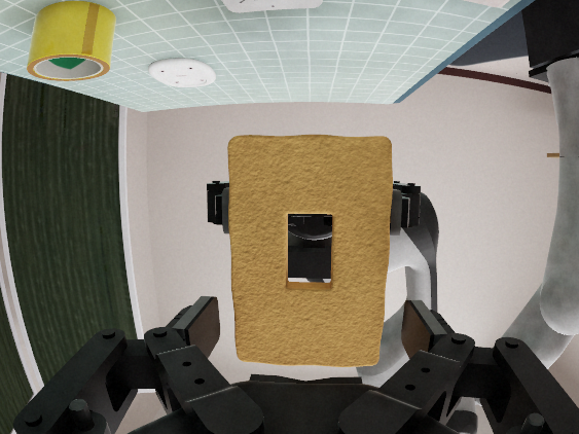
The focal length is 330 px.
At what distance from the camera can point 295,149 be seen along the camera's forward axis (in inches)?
5.57

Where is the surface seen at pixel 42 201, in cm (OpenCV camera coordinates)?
(-91.2, -6.5, 99.0)

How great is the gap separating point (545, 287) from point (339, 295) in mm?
371

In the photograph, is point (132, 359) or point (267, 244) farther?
point (267, 244)

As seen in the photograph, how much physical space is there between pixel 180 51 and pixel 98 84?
23.8cm

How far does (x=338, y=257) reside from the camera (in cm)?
14.6

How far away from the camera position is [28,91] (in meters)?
0.911

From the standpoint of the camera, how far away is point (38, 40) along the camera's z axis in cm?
23.2

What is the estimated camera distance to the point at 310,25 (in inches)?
14.23

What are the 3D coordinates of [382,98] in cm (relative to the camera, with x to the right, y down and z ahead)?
(22.3, -29.1, 75.1)

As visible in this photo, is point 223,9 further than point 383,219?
Yes

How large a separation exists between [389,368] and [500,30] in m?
0.959

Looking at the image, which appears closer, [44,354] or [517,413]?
[517,413]

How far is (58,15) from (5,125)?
108.5cm

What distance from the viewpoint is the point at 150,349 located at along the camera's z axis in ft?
0.304

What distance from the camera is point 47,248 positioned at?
101.5cm

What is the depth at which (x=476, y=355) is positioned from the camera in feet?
0.302
